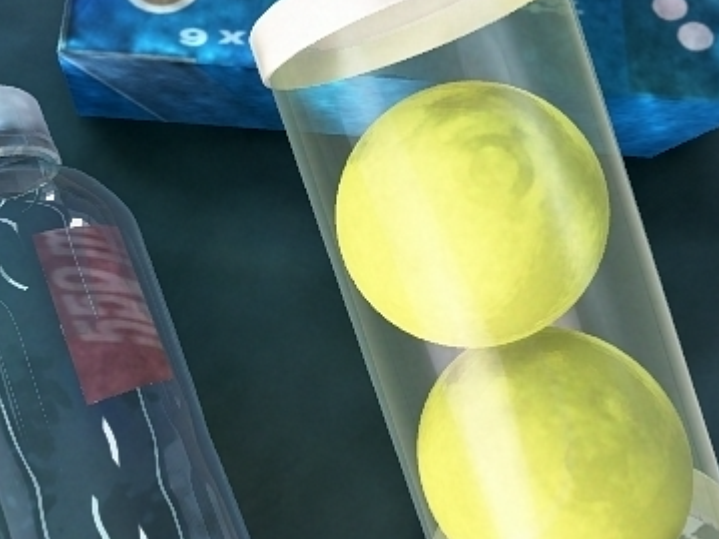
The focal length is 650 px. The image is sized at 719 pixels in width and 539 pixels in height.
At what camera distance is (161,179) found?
217 millimetres

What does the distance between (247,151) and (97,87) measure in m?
0.053

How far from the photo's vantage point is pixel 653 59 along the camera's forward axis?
0.645 ft

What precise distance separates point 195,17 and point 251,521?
5.87 inches

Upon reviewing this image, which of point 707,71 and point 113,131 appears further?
point 113,131

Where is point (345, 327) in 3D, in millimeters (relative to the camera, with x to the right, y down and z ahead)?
(-5, 19, 212)

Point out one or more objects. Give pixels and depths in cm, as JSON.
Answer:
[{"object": "clear plastic bottle", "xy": [95, 457], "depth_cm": 14.1}]

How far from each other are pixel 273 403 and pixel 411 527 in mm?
55

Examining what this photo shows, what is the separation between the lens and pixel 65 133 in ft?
0.711

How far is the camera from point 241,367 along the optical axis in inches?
8.09

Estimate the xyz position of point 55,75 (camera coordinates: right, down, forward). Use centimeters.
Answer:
(-10.8, -6.9, 22.1)

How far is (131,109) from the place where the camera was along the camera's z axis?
0.694 feet

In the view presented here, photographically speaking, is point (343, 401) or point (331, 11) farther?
point (343, 401)

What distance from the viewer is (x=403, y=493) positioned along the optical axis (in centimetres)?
20.3

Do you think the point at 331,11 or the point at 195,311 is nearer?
the point at 331,11

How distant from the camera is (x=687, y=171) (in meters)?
0.241

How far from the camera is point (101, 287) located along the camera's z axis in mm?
154

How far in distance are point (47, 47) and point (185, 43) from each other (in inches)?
3.05
